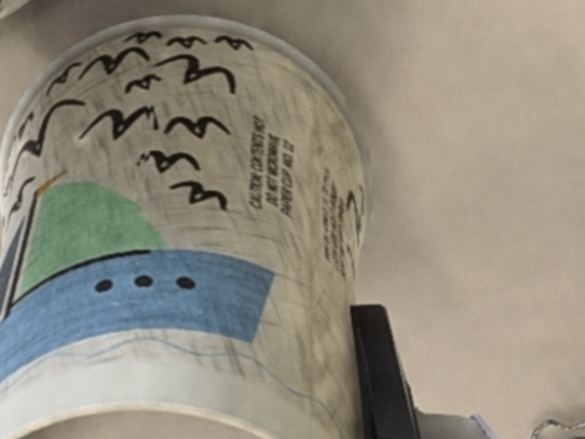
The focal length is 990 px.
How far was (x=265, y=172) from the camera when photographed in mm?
177

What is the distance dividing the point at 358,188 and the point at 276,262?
6.5cm

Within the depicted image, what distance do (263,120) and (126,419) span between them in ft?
0.248

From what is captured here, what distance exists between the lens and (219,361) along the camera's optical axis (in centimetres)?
12.9

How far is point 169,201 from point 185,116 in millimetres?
30

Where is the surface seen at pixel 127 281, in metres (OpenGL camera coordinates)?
(-0.024, -0.009, -0.140)

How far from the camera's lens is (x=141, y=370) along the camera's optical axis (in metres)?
0.125

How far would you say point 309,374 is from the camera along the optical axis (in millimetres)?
139

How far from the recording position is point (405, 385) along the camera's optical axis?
0.157m

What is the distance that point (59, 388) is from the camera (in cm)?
12.4

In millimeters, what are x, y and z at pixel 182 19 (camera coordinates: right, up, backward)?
(-24, 43, -211)

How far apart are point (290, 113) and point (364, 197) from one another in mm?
39

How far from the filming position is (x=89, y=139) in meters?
0.183

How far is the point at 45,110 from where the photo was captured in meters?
0.205

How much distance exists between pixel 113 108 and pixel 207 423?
0.077 m

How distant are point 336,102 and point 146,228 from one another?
81 millimetres

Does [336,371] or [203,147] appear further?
[203,147]

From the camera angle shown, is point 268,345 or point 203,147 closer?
point 268,345

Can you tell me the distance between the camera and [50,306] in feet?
0.461

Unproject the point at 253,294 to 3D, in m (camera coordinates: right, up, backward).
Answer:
(-0.006, -0.011, -0.144)
